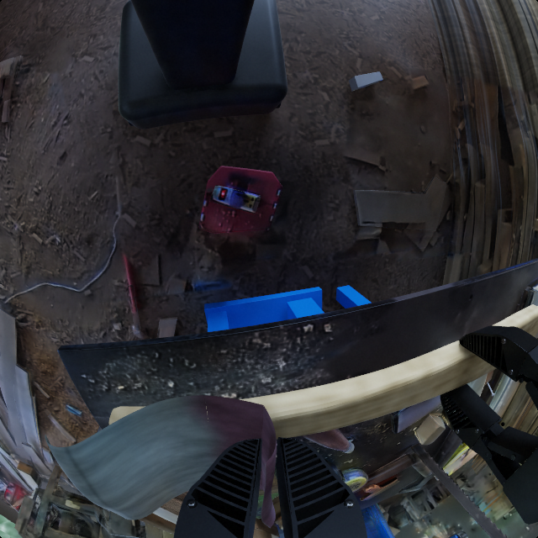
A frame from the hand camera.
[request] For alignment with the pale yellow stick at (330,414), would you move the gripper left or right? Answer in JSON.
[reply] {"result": "right"}
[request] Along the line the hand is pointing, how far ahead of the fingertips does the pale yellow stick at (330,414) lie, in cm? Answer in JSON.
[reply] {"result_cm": 3.1}
